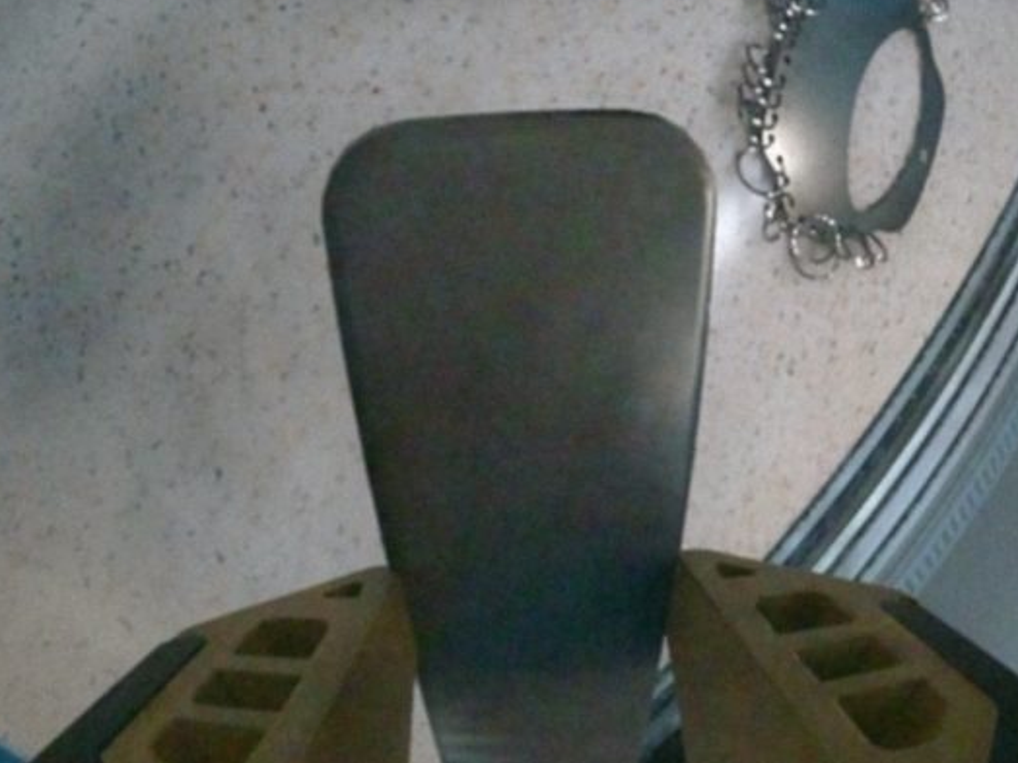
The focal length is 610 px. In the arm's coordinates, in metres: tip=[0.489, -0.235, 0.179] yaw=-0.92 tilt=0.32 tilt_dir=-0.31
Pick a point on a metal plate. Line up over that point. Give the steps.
Metal plate: at (803, 96)
Where the gripper would land: (423, 383)
Error right in the image ≈ 0.166 m
Error up in the image ≈ 0.110 m
Image right, in the arm's axes = (cos(yaw), sin(yaw)) = (cos(-0.92), sin(-0.92)) = (0.606, -0.796)
Image up, in the arm's axes = (-sin(yaw), cos(yaw)) = (0.796, 0.606)
Move = error right · image right + error up · image up = 0.166 · (0.606, -0.796) + 0.110 · (0.796, 0.606) = (0.188, -0.065) m
Goal = tip + move = (0.489, -0.235) + (0.188, -0.065) = (0.677, -0.300) m
Distance to move = √(0.188² + (-0.065)²) = 0.199 m
Already lined up (within 0.02 m)? 0.199 ≥ 0.02, so no
